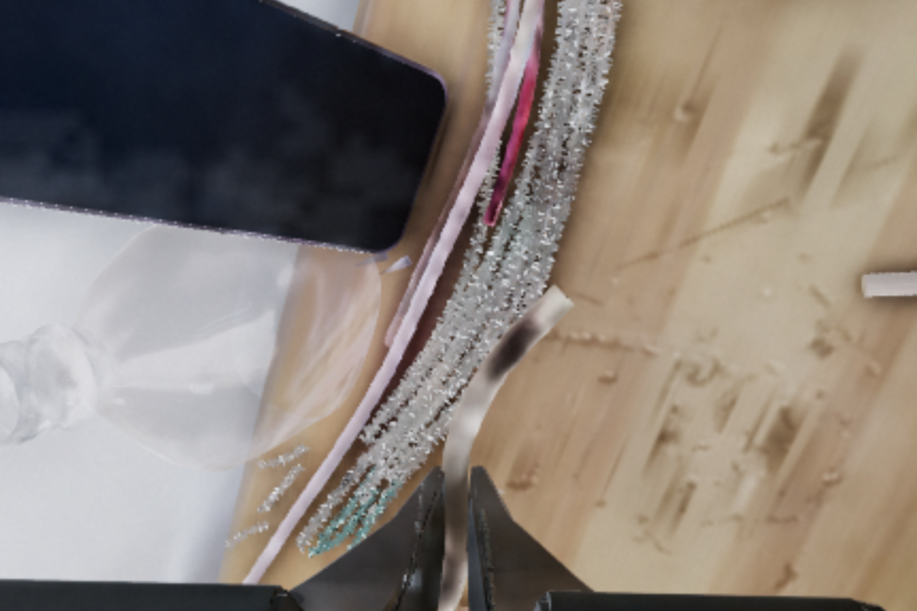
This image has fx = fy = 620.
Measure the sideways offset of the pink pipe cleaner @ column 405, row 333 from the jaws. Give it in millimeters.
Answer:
Left 28 mm
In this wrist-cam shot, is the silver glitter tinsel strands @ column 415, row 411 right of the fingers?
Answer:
No
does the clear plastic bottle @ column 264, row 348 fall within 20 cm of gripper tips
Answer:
Yes
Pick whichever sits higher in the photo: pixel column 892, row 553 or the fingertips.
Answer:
The fingertips
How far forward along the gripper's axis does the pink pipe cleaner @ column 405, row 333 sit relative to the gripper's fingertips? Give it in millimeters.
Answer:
102 mm
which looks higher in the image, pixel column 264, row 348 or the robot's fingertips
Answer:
Pixel column 264, row 348
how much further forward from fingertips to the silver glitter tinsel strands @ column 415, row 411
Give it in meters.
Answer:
0.079 m
